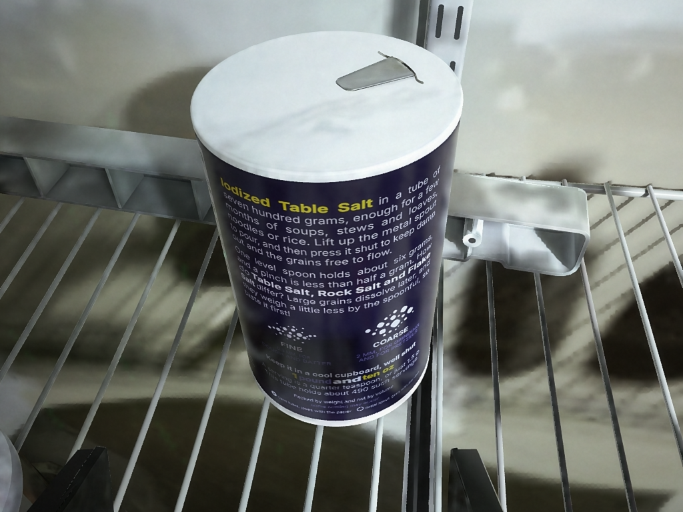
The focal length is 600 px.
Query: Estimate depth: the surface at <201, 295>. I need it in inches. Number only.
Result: 21.7
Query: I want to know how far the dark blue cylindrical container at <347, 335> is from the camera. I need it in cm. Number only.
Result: 21.1
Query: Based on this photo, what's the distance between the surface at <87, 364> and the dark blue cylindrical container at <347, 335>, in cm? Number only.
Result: 54.2
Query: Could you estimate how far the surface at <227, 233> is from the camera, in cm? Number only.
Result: 19.8
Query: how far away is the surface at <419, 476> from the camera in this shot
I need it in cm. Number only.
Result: 26.0
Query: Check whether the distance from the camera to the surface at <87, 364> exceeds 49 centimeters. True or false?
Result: true
